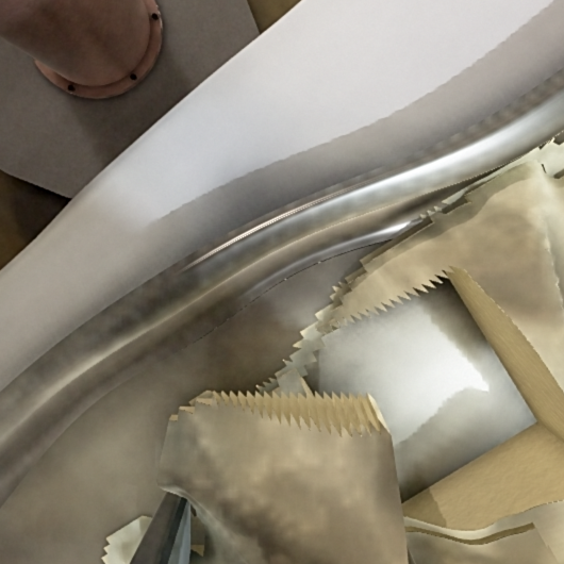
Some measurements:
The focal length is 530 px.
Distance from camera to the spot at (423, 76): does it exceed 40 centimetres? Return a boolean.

False

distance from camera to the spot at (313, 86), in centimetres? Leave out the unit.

17.6

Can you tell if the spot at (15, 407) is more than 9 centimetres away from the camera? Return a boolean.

True

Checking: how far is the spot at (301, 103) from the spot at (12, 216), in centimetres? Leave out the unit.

83.4

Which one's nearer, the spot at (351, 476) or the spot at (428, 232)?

spot at (351, 476)

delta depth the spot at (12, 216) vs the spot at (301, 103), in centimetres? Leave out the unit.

69.8

